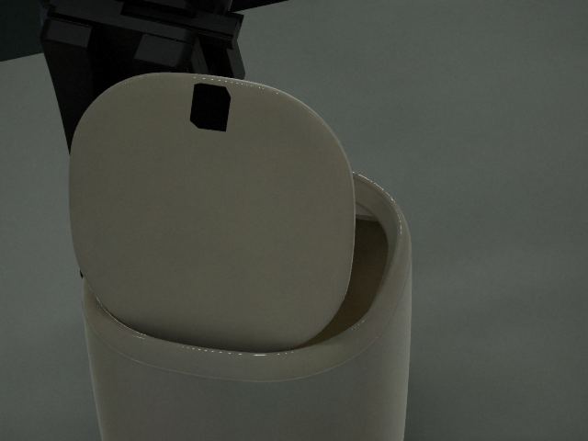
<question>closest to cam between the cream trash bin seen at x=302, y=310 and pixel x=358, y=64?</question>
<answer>the cream trash bin seen at x=302, y=310</answer>
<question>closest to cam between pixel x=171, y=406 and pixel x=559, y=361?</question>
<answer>pixel x=171, y=406</answer>
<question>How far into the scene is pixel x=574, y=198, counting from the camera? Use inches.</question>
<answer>44.9 inches</answer>
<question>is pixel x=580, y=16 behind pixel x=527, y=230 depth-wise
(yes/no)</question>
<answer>yes</answer>
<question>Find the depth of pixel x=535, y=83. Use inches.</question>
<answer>48.6 inches</answer>
